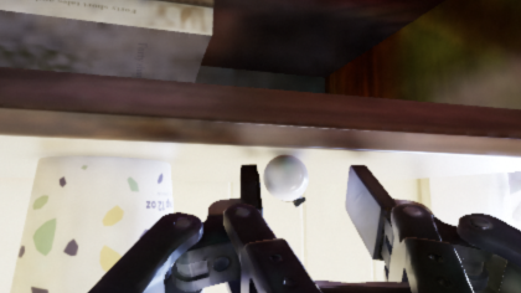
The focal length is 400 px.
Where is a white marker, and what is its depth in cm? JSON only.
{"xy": [284, 174], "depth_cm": 14.0}
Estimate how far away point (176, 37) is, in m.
0.281
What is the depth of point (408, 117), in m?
0.150
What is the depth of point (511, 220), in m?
0.491
